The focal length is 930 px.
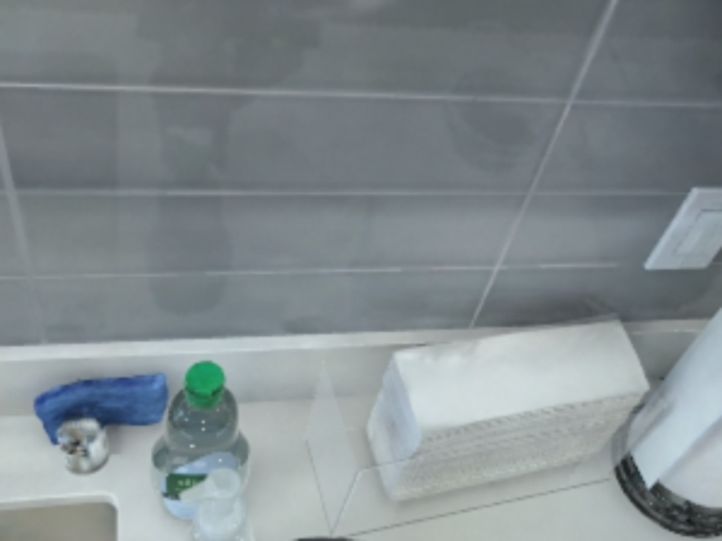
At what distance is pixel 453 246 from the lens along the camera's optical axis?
817mm

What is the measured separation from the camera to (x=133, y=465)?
0.899 meters

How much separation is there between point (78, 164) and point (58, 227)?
0.072 m

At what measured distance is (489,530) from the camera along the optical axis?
0.911 m

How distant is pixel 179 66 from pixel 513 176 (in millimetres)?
283

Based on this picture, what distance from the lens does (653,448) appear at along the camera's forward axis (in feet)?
2.953

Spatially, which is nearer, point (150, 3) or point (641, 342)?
point (150, 3)

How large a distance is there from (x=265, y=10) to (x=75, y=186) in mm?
206

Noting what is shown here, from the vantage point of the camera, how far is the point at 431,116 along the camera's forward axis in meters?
0.685

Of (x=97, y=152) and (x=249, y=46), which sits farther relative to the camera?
(x=97, y=152)

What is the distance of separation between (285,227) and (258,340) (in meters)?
0.163

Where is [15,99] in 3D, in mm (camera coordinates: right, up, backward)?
(-224, 111, -622)

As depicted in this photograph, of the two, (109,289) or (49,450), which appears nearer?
(109,289)

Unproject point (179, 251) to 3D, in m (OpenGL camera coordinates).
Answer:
(-0.148, 0.015, -0.769)

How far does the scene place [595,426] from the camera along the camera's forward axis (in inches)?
35.29

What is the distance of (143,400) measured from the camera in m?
0.886

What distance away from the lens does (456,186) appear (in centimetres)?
75.2
